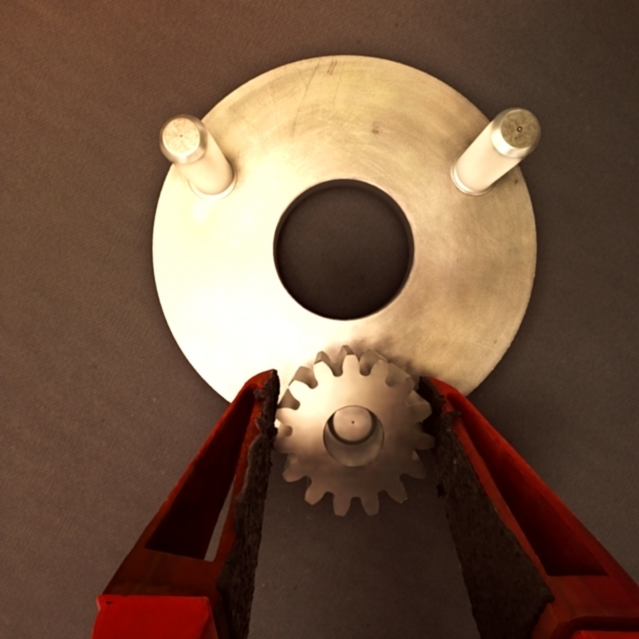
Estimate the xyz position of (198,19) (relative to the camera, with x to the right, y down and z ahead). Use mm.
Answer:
(-46, -114, 123)

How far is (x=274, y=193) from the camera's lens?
0.379 feet

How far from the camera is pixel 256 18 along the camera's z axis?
123 mm

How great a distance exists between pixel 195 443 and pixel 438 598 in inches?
4.39

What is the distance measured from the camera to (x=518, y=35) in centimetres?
12.2

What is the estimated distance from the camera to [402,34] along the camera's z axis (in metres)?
0.123

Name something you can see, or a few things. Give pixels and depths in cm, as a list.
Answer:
- gear (399, 440): 8.3 cm

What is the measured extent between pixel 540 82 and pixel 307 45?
8.9 centimetres

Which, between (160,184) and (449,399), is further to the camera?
(160,184)

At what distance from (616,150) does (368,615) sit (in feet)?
0.662

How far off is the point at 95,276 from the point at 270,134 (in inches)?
3.36

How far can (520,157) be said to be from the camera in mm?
91

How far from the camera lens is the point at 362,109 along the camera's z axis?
115 millimetres

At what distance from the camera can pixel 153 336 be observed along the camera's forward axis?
125mm

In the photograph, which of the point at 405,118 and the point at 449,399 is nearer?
the point at 449,399

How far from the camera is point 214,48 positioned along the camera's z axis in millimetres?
123

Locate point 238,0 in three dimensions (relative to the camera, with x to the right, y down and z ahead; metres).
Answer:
(-0.031, -0.121, 0.123)
